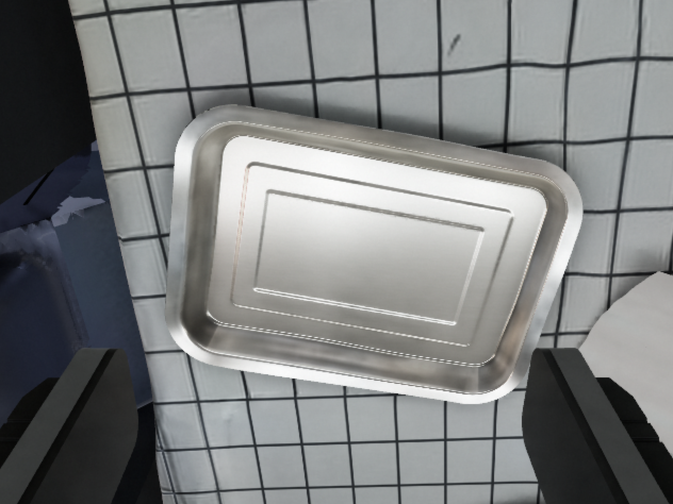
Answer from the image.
How far from the camera would you say the spot at <359, 265> is? Tell me briefly. Roughly 42.6 cm.
How far from the camera would you say the metal tray near <422, 258> is? Tell me briefly. Roughly 42.2 cm.
How far from the camera would you say the spot at <51, 72> is? Tell me briefly. Roughly 52.0 cm.
How far from the camera would you say the spot at <104, 355> is? Tell me briefly. Roughly 10.7 cm.
How far from the camera would you say the spot at <133, 50> is? Tell me briefly. Roughly 37.2 cm.
